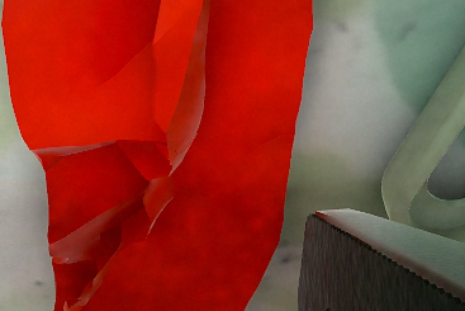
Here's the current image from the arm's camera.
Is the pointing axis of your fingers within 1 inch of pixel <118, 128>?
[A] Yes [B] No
[A] Yes
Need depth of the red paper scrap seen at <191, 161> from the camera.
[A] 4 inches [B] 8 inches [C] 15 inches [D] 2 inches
[A] 4 inches
